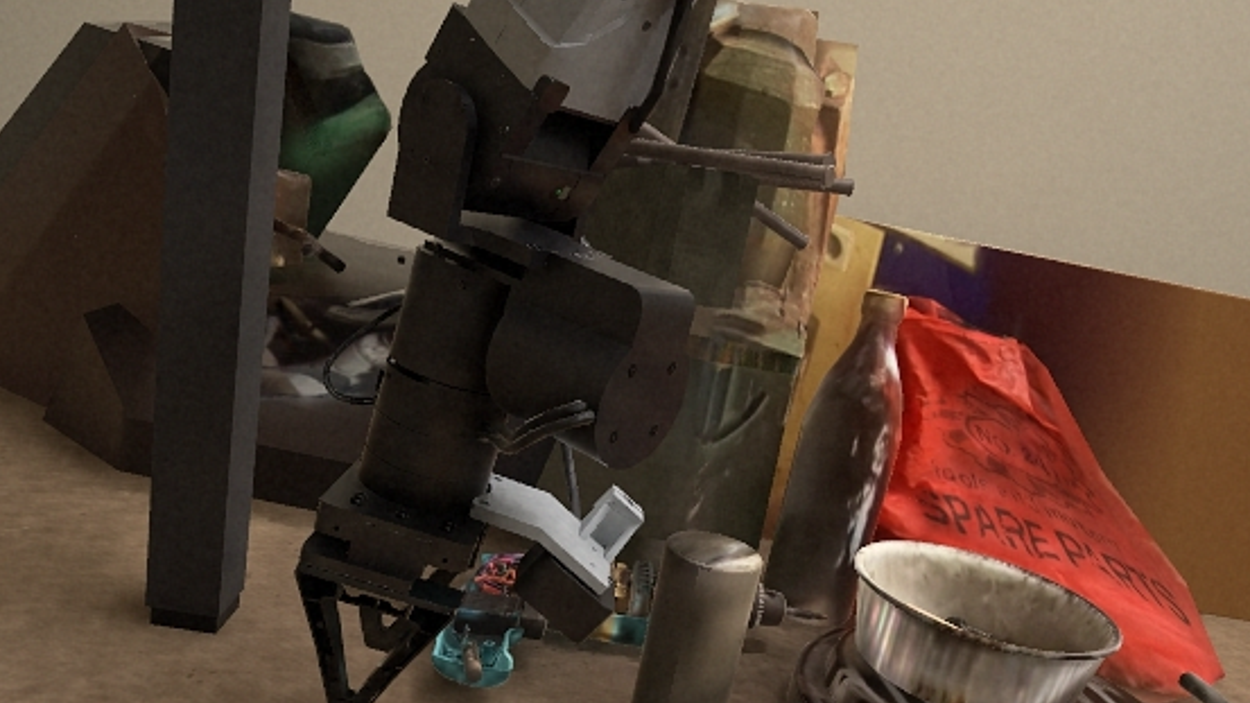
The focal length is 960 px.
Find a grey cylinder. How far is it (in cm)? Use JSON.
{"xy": [697, 677], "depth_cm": 49.2}
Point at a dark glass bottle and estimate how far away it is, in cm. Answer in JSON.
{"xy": [841, 410], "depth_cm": 69.7}
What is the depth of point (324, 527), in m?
0.39
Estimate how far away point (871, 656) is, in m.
0.59
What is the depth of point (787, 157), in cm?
56.4
